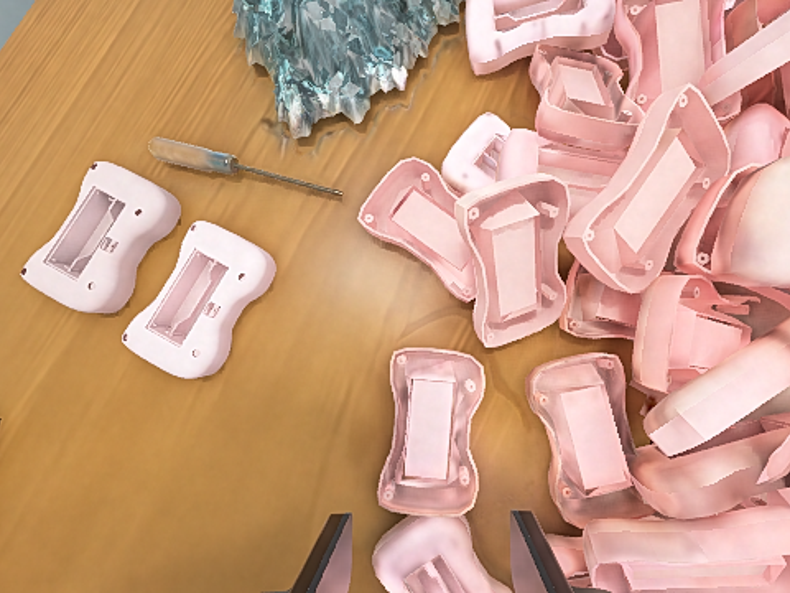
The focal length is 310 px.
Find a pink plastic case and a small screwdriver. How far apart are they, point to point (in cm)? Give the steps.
Pink plastic case: at (195, 350), depth ≈ 17.1 cm
Small screwdriver: at (171, 154), depth ≈ 18.7 cm
Offset across the image ≈ 11.8 cm
Depth offset = 18.7 - 17.1 = 1.6 cm
Total distance = √(offset across the image² + depth offset²) = √(11.8² + 1.6²) = 11.9 cm
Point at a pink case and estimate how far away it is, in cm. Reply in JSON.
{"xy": [514, 233], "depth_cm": 14.5}
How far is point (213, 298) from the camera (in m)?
0.174
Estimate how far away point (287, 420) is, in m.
0.183
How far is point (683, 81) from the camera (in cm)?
16.5
